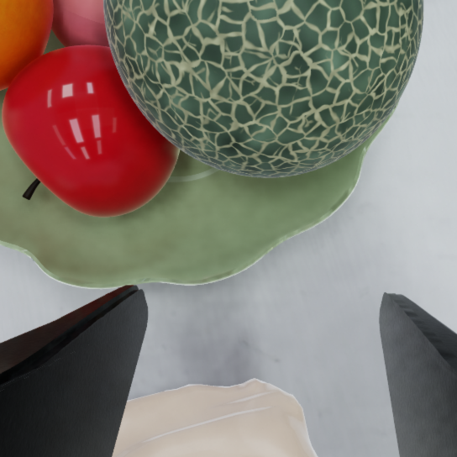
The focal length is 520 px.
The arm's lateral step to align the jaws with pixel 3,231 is 11.8 cm to the left.
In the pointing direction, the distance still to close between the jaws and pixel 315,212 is 7.4 cm.
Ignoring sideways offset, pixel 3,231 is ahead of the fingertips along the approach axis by 6.2 cm.
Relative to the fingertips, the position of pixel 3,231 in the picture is higher.
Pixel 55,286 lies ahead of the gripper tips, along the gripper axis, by 7.1 cm.
